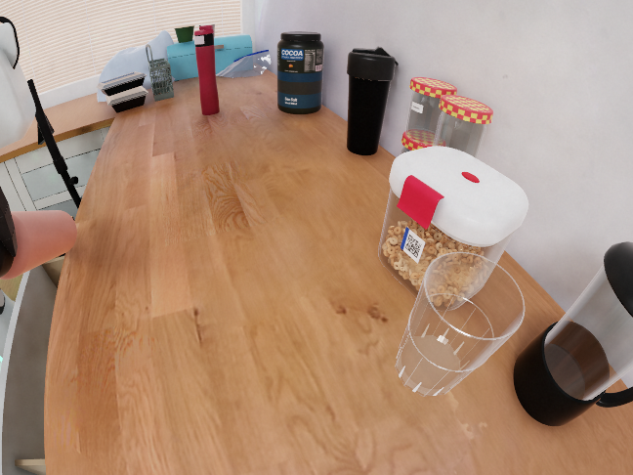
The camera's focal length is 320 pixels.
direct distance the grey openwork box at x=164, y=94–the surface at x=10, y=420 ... 108.8 cm
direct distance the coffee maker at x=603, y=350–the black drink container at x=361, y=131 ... 55.7 cm
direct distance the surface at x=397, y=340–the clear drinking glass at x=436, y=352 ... 11.0 cm
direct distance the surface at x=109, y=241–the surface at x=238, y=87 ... 87.9 cm
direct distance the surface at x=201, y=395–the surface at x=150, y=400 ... 5.4 cm
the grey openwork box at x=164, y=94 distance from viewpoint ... 97.5 cm
